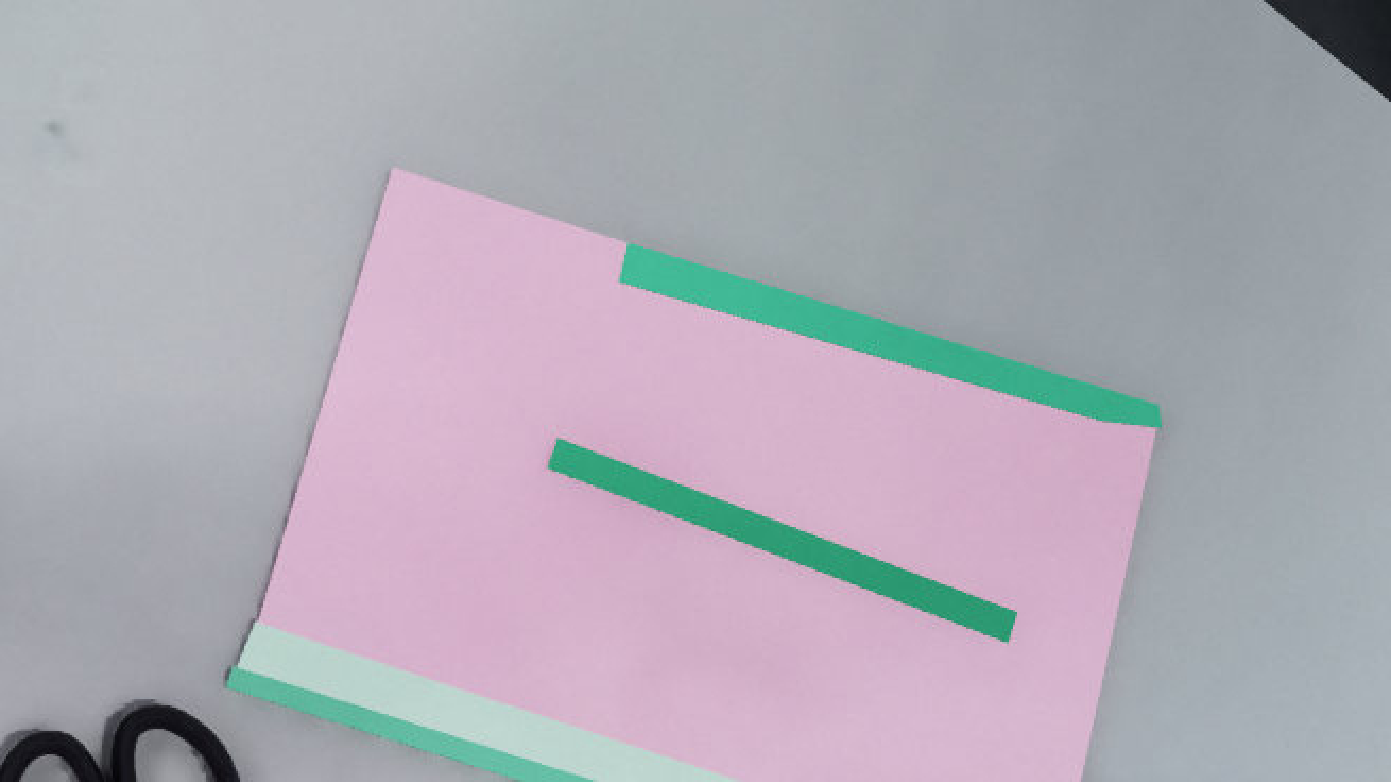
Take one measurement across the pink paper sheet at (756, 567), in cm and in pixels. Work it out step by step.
Physical size: about 21.0 cm
Opposite edges: (314, 430), (1104, 675)
Size in the image = sqrt((1104 - 314)^2 + (675 - 430)^2) = 827 px
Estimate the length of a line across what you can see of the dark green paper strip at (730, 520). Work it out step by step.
Physical size: about 12.5 cm
Opposite edges: (552, 453), (1012, 627)
Size in the image = sqrt((1012 - 552)^2 + (627 - 453)^2) = 492 px
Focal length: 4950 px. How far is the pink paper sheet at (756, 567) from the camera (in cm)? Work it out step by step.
Depth = focal length * physical size / size in the image = 4950 * 21.0 / 827 = 125.7 cm
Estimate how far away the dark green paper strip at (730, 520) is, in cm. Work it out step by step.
Depth = focal length * physical size / size in the image = 4950 * 12.5 / 492 = 125.8 cm
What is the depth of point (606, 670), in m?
1.240
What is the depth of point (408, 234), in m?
1.279
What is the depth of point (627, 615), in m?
1.246
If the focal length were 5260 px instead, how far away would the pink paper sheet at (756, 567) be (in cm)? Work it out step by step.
Depth = focal length * physical size / size in the image = 5260 * 21.0 / 827 = 133.6 cm
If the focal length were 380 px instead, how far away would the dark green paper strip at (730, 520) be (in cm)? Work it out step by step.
Depth = focal length * physical size / size in the image = 380 * 12.5 / 492 = 9.7 cm
